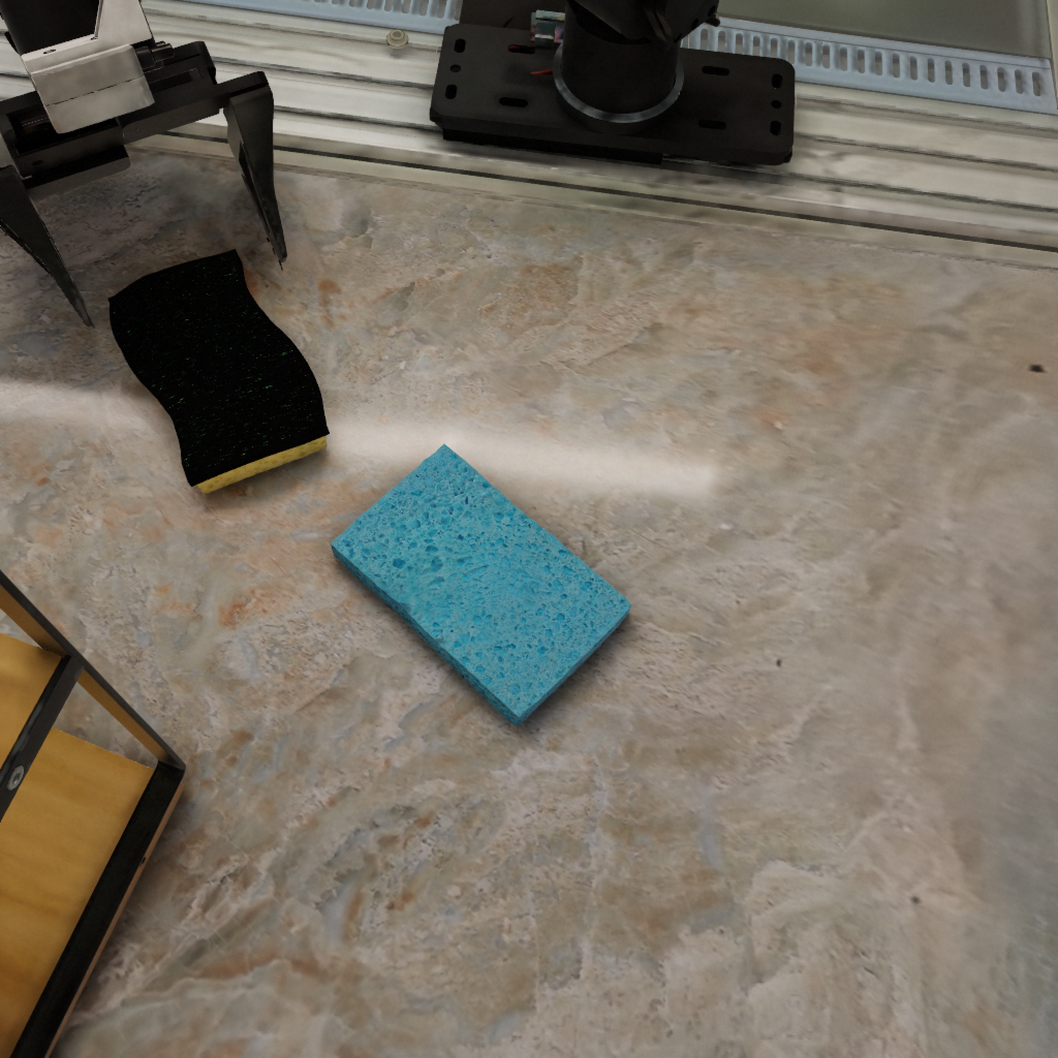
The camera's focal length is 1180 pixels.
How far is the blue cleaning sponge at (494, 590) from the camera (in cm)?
55.6
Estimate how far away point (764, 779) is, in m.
0.52
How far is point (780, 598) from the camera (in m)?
0.56
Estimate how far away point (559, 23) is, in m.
0.67
